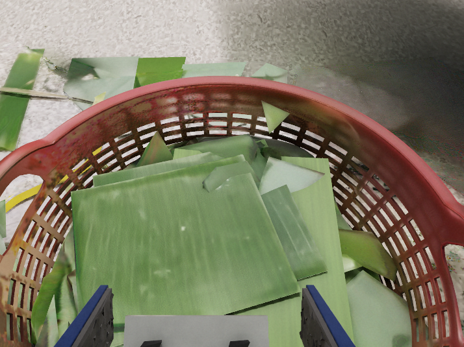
Fingertips to the red plastic basket at (364, 139), what's the distance? -> ~33.0cm.
Fingertips to the spot at (359, 285), what's the distance? -> ~29.6cm.
Fingertips to the spot at (143, 296), what's the distance? -> ~20.0cm.
Fingertips to the spot at (121, 320), what's the distance? -> ~20.0cm.
